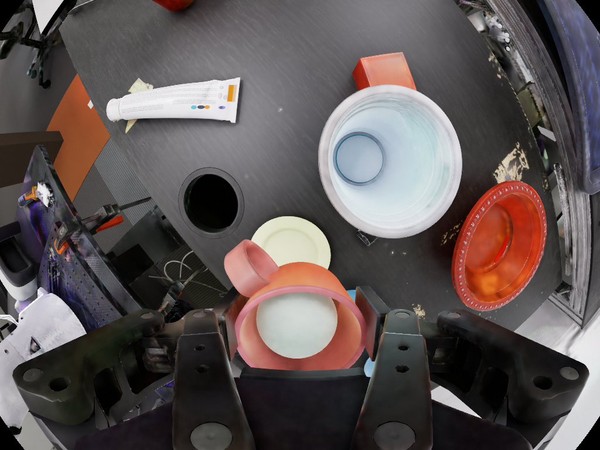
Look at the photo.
(1) Camera-to-red bowl at pixel column 505, row 254 range? Answer in a sentence.
Solution: The camera is 27.6 cm from the red bowl at pixel column 505, row 254.
(2) Report the depth value at the white tube at pixel column 196, row 98. Answer in a sentence.
Solution: It's 22.8 cm away.
(3) Camera-to-surface at column 285, row 286 range? Tell me briefly.
Solution: About 9.0 cm from the camera.
(4) How far from the camera would you say the bar clamp at pixel column 100, row 222 is? Tell me briefly.
Solution: Roughly 32.8 cm from the viewpoint.
(5) I'd like the distance from the camera to the surface at column 485, row 244. Tell me briefly.
Solution: Close to 27.6 cm.
